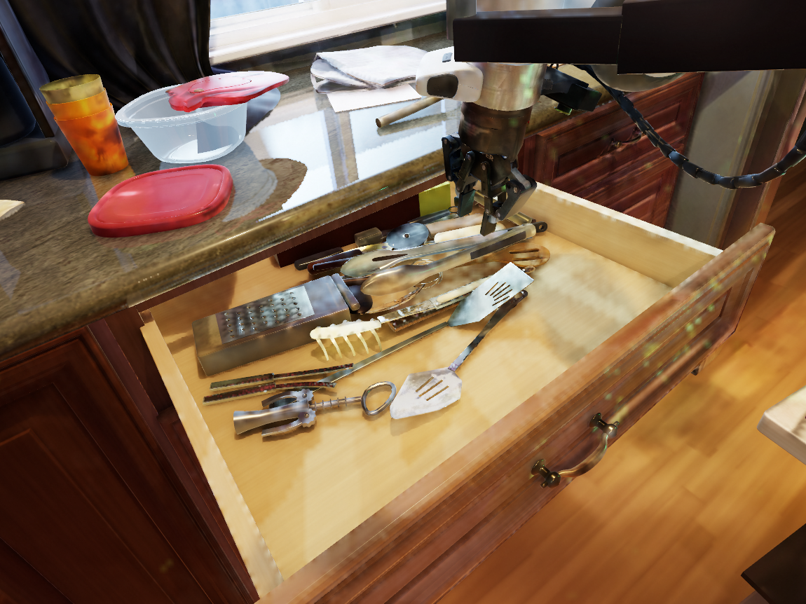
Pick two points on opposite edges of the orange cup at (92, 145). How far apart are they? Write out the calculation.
True size ≈ 8.9 cm
Endpoints: (84, 117), (101, 175)
Size in the image = sqrt((101 - 84)^2 + (175 - 117)^2) = 60 px
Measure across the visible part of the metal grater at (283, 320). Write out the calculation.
True size ≈ 19.7 cm
Endpoints: (196, 350), (354, 297)
Size in the image = sqrt((354 - 196)^2 + (350 - 297)^2) = 167 px
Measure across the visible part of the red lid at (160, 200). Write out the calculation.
True size ≈ 16.7 cm
Endpoints: (89, 212), (231, 189)
Size in the image = sqrt((231 - 89)^2 + (212 - 189)^2) = 144 px
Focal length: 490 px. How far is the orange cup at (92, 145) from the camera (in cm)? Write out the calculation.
Depth = focal length * true size / size in the image = 490 * 8.9 / 60 = 72.7 cm
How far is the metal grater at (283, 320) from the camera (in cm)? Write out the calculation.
Depth = focal length * true size / size in the image = 490 * 19.7 / 167 = 57.8 cm
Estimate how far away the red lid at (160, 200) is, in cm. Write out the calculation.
Depth = focal length * true size / size in the image = 490 * 16.7 / 144 = 56.8 cm
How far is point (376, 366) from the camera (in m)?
0.579
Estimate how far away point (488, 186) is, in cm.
57.4
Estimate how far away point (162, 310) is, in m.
0.712
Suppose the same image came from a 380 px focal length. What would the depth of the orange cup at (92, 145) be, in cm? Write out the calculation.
Depth = focal length * true size / size in the image = 380 * 8.9 / 60 = 56.4 cm
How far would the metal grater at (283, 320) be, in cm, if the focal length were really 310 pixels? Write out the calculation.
Depth = focal length * true size / size in the image = 310 * 19.7 / 167 = 36.6 cm
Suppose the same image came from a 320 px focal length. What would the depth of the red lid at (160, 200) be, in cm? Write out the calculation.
Depth = focal length * true size / size in the image = 320 * 16.7 / 144 = 37.1 cm
